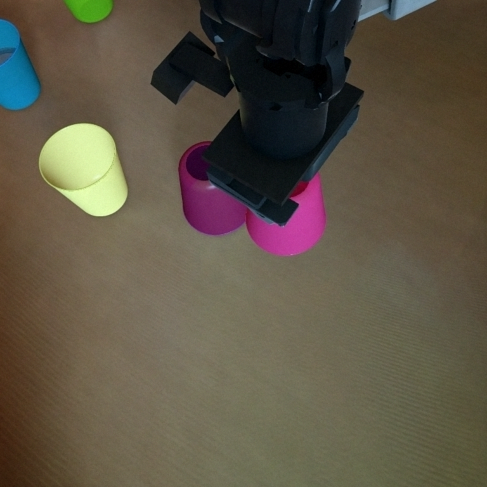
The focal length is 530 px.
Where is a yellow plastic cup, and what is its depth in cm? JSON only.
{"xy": [63, 162], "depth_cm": 55.9}
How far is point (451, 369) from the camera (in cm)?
49.3
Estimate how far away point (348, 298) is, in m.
0.53
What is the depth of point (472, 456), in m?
0.46
